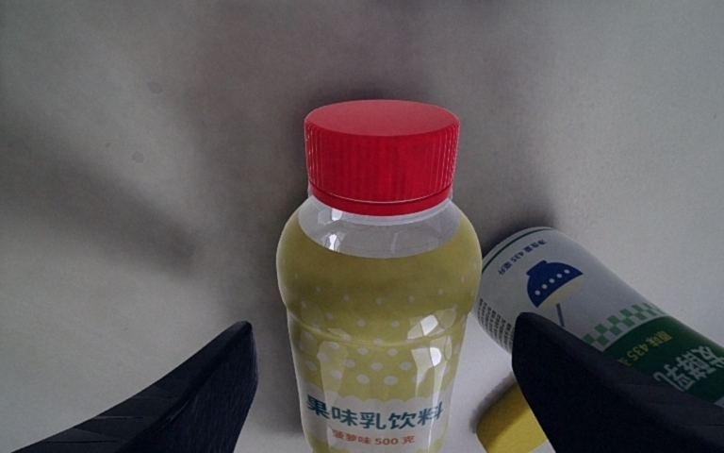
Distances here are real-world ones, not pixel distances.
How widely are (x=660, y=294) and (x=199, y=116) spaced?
342mm

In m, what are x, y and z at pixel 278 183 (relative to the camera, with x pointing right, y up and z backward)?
(-0.029, 0.015, -0.125)

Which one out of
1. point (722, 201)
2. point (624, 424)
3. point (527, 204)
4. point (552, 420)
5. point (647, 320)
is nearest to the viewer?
point (624, 424)

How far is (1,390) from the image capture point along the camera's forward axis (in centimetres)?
12.6

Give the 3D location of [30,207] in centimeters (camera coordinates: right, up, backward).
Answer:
(-9.4, 0.5, -10.2)

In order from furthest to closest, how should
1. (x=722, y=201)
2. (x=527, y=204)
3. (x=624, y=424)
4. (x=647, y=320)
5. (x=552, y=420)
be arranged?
(x=722, y=201) → (x=527, y=204) → (x=647, y=320) → (x=552, y=420) → (x=624, y=424)

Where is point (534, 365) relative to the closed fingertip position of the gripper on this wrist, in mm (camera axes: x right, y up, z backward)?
(43, -2, 15)

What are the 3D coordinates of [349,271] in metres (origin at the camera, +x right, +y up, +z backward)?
(-0.003, -0.011, -0.086)

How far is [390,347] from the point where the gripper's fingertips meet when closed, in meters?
0.027

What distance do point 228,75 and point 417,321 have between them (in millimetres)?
86

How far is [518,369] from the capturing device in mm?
116

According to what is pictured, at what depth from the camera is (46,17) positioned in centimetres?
8.4

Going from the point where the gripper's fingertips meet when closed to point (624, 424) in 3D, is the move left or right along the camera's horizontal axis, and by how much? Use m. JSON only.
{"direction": "right", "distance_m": 0.043}

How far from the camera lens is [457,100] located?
0.133 meters

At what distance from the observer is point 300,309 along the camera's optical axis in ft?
0.308

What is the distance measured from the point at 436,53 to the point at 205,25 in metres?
0.072

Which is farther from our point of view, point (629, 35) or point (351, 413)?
point (629, 35)

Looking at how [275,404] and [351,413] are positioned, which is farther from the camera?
[275,404]

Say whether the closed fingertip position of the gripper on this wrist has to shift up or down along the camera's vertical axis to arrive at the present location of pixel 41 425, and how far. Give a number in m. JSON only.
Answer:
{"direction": "down", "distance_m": 0.039}

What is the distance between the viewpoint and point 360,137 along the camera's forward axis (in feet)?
0.250

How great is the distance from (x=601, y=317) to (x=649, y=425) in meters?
0.081

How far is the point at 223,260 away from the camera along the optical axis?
0.433ft

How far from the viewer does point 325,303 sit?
0.088 metres

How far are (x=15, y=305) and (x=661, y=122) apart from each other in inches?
11.00

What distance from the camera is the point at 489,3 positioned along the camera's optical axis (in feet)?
0.393

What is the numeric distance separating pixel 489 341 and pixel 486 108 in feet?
0.489
